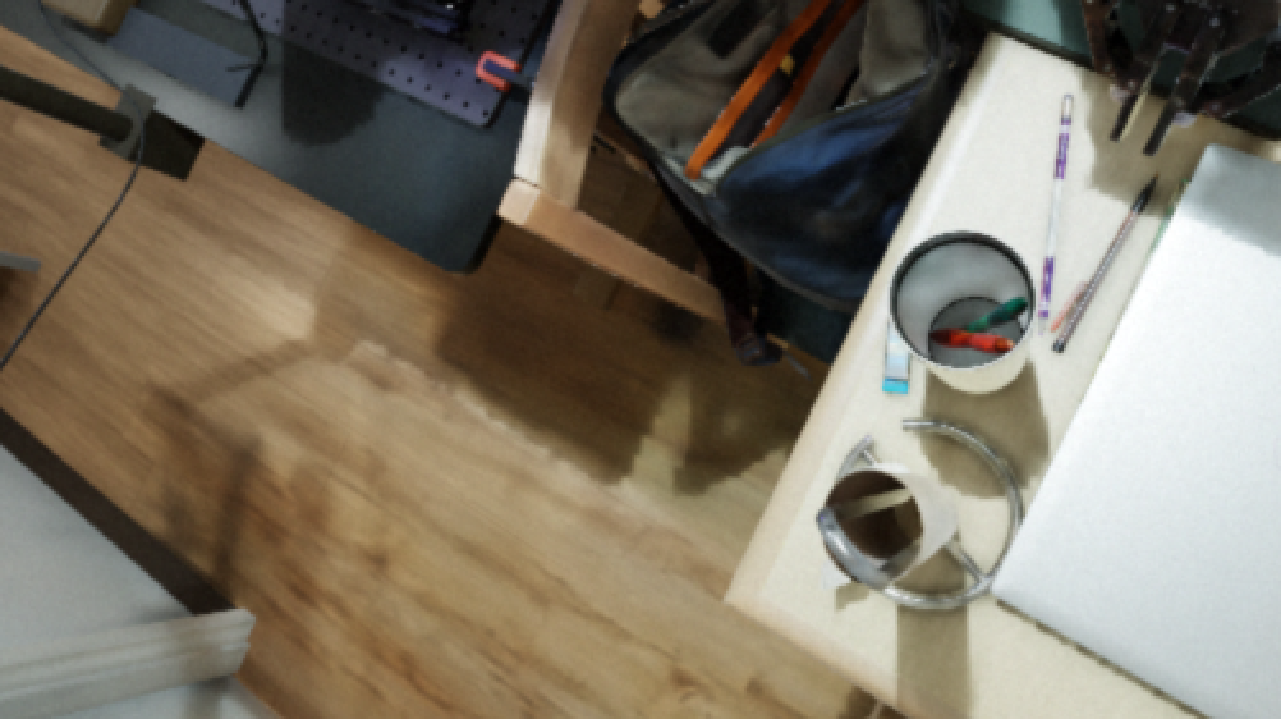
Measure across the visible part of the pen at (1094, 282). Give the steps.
Real size ≈ 14.5 cm
Endpoints: (1056, 351), (1157, 174)
Size in the image = √((1157 - 1056)² + (351 - 174)²) = 204 px
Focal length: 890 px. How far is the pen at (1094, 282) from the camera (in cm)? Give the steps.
Depth = focal length × real size / size in the image = 890 × 14.5 / 204 = 63.3 cm
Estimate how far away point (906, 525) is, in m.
0.66
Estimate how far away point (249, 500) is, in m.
1.86
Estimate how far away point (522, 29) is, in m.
0.84
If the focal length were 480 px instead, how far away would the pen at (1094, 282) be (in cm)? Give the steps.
Depth = focal length × real size / size in the image = 480 × 14.5 / 204 = 34.1 cm
